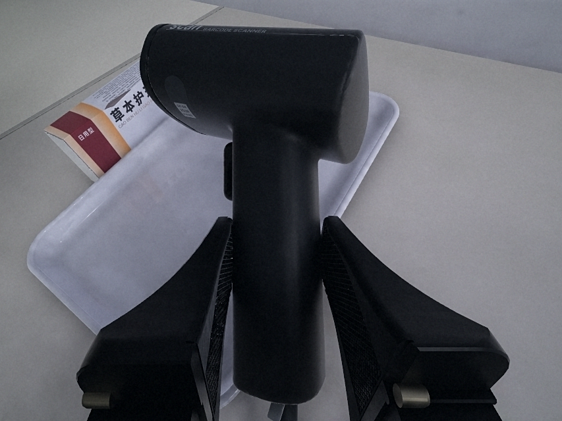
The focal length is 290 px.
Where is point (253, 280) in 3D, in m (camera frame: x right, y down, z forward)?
(-0.011, 0.027, 0.110)

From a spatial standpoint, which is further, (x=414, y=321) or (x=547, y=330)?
(x=547, y=330)

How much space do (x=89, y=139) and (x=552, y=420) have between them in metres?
0.313

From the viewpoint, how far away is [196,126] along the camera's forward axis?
14.9 centimetres

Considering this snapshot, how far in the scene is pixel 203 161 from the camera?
24.9 centimetres

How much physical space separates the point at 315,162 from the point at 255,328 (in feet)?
0.239

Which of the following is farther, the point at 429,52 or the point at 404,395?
the point at 429,52

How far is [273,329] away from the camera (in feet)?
0.347

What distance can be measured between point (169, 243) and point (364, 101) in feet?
0.509

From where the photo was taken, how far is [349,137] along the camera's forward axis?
12.3cm

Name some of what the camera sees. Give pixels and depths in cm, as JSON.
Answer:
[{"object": "black barcode scanner", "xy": [237, 70], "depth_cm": 10.5}]

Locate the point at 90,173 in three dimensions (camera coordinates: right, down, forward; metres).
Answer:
(-0.164, -0.032, 0.237)

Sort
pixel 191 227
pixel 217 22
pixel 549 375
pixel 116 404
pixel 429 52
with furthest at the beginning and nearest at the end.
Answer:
1. pixel 217 22
2. pixel 429 52
3. pixel 191 227
4. pixel 549 375
5. pixel 116 404

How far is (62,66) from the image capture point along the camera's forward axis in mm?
430

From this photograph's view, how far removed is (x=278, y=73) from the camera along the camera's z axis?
0.099 m

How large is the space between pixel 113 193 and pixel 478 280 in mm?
266

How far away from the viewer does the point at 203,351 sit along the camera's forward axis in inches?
2.55

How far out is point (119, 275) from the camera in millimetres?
193
